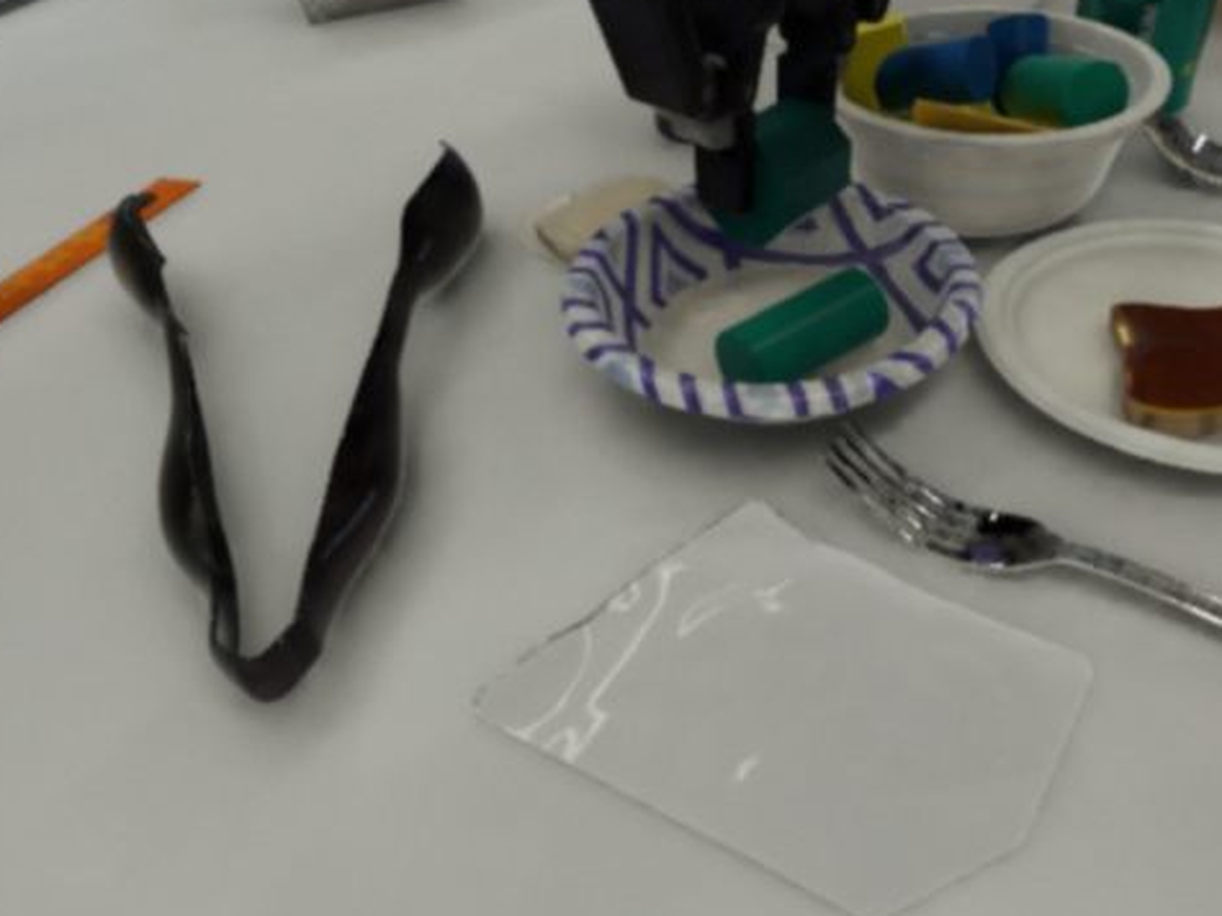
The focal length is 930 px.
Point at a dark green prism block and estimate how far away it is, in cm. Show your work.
Position in the image: (791, 194)
Edges: (753, 141), (807, 216)
Span in pixels = sqrt((807 - 753)^2 + (216 - 141)^2) = 92 px
Real span ≈ 3.2 cm
Distance = focal length * real span / span in pixels = 930 * 3.2 / 92 = 32.3 cm
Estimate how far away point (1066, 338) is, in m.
0.354
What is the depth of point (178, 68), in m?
0.628
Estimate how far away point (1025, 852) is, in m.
0.215
